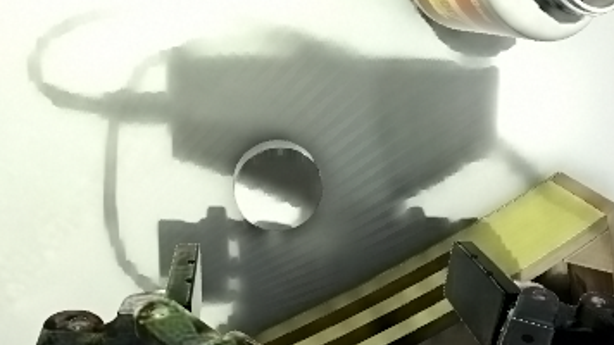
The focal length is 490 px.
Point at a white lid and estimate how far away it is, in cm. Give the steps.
Location: (269, 168)
Edges: (232, 185), (322, 185)
Apparent size = 322 − 232 = 90 px
Physical size ≈ 3.9 cm
Distance = focal length × physical size / apparent size = 490 × 3.9 / 90 = 21.2 cm
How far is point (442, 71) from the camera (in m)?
0.210
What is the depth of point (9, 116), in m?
0.210
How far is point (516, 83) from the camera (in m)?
0.212
